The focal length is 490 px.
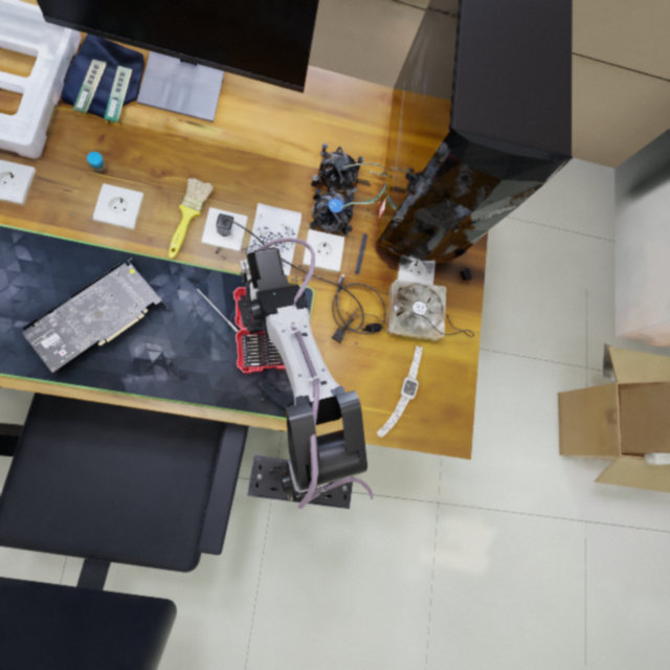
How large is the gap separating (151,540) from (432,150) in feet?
3.44

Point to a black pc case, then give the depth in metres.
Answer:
(475, 60), 0.756 metres

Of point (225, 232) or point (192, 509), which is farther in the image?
point (192, 509)

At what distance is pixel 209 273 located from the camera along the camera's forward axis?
105.8 centimetres

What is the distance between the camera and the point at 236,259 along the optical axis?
3.542 feet

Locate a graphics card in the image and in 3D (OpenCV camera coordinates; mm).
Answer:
(50,339), at (-541, 9, 933)

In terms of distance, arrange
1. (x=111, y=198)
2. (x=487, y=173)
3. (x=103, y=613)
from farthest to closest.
(x=111, y=198), (x=103, y=613), (x=487, y=173)

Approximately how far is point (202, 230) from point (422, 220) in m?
0.48

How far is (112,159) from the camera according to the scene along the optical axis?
107.5cm

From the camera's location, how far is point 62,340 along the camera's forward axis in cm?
93.7

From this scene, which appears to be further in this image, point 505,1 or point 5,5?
point 5,5

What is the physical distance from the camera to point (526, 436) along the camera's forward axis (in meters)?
1.92

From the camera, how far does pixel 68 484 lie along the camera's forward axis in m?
1.15

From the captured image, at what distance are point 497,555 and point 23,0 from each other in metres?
2.15

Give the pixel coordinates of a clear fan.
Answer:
[420, 328]

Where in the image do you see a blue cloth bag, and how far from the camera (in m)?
(114, 53), 1.107 m

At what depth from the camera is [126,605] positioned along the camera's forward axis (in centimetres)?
98.0

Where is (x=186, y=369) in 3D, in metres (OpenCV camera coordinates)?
(-0.304, 0.070, 1.005)

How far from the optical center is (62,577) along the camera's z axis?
1.52m

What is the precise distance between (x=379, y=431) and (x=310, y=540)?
82.0cm

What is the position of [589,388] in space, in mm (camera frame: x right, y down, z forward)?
(937, 198, 1802)
